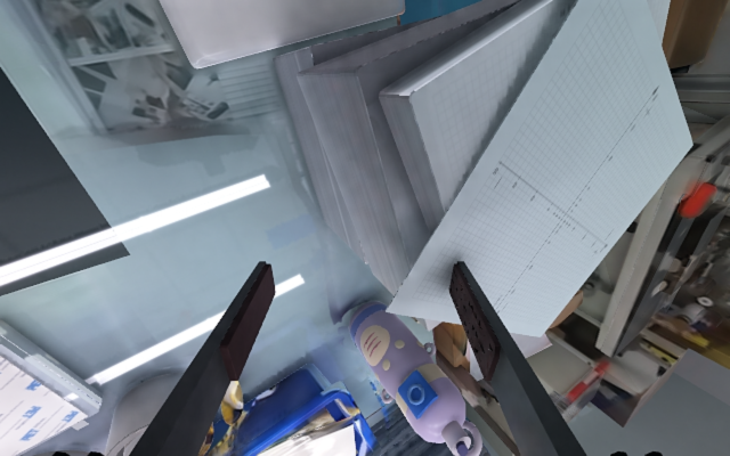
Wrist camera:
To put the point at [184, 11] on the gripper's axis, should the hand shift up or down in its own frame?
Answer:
In the tool frame, pointing straight at the point at [184, 11] requires the gripper to move up.
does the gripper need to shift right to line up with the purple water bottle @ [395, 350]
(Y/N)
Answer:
Y
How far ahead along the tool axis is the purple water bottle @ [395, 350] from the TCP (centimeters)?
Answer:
Along the gripper's pointing direction, the purple water bottle @ [395, 350] lies ahead of the fingertips by 12.0cm.
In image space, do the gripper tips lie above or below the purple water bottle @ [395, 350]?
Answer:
The gripper tips appear above the purple water bottle @ [395, 350] in the camera image.
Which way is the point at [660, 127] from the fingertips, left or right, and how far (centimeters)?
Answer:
For the fingers to line up with the point at [660, 127], the hand should shift 18.5cm right.
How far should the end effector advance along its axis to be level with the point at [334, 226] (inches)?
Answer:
Along where the gripper points, the separation between its tips and the point at [334, 226] is 5.9in.
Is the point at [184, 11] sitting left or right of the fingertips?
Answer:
Relative to the gripper, the point at [184, 11] is on the left.
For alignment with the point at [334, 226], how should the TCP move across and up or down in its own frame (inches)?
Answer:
To center the point at [334, 226] on the tool axis, the gripper moves 1.2in left and 1.7in down.
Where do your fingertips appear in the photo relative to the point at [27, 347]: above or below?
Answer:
In the photo, the fingertips are above the point at [27, 347].
